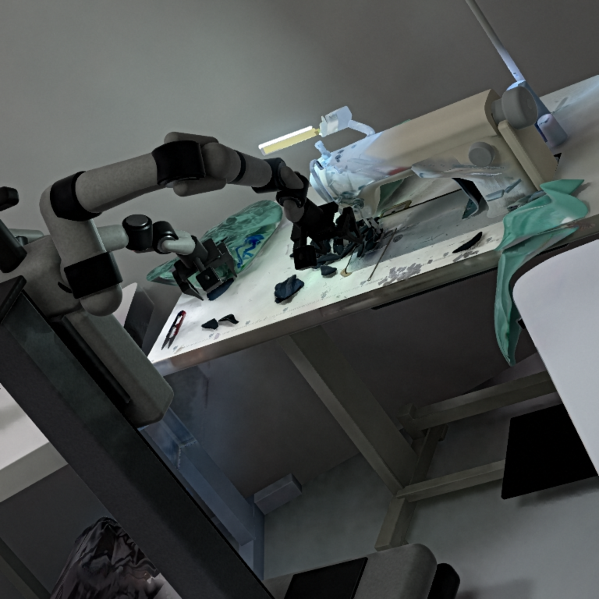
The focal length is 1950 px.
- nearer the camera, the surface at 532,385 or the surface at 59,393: surface at 59,393
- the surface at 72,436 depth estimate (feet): 12.0
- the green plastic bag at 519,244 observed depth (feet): 12.1
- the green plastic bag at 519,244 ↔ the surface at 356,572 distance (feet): 2.8
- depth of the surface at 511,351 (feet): 12.3
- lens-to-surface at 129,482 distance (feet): 12.1
